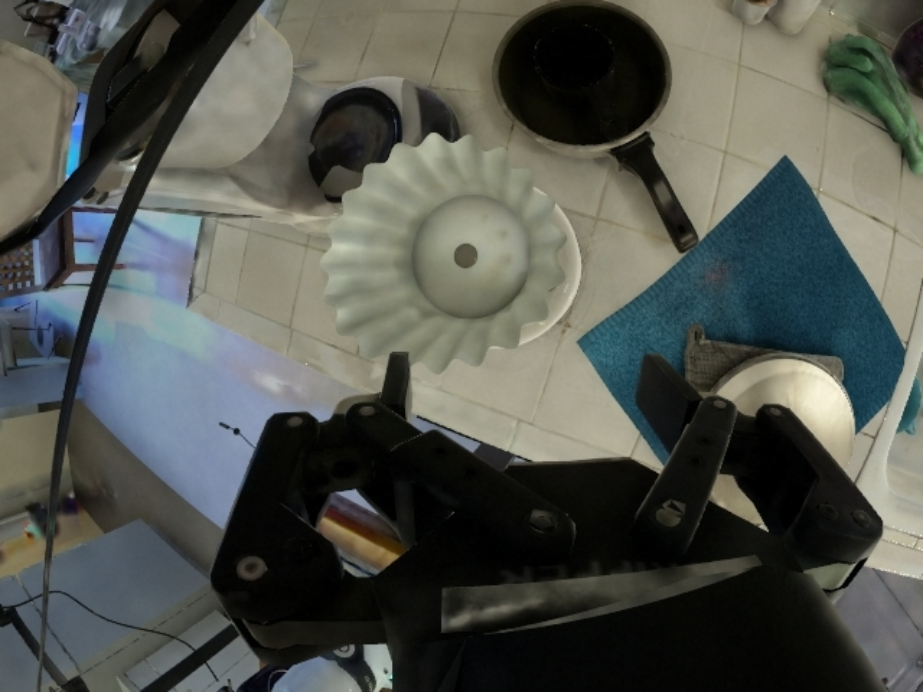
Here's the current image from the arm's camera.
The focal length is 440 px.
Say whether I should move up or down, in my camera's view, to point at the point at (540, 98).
Up
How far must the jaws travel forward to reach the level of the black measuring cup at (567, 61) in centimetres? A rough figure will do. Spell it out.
Thirty-three centimetres
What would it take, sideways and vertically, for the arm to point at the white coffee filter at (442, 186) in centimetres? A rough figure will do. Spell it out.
Left by four centimetres, then up by six centimetres
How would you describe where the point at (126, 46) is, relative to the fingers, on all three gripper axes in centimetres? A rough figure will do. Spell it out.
Left by twenty-eight centimetres, then up by twenty centimetres, then forward by fourteen centimetres
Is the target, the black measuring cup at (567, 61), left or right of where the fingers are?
Right
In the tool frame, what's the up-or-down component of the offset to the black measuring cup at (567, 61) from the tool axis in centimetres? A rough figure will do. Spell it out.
Up by twenty centimetres
